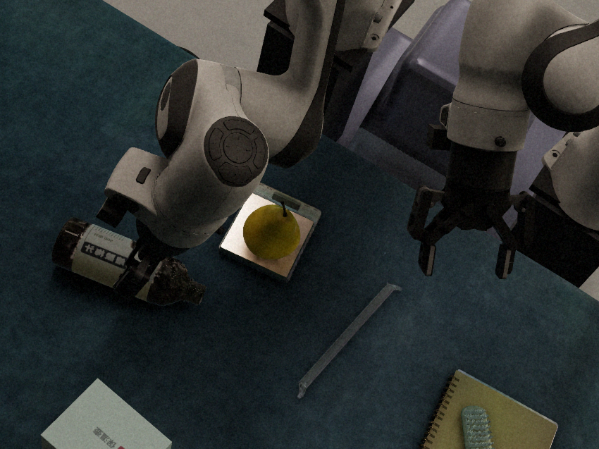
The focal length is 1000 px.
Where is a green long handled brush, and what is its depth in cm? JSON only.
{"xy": [471, 421], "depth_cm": 127.7}
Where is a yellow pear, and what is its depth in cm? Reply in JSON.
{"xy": [268, 225], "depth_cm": 129.7}
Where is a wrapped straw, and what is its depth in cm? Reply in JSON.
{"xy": [369, 309], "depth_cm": 134.8}
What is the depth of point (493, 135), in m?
1.09
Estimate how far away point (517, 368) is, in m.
1.36
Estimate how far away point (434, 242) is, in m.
1.15
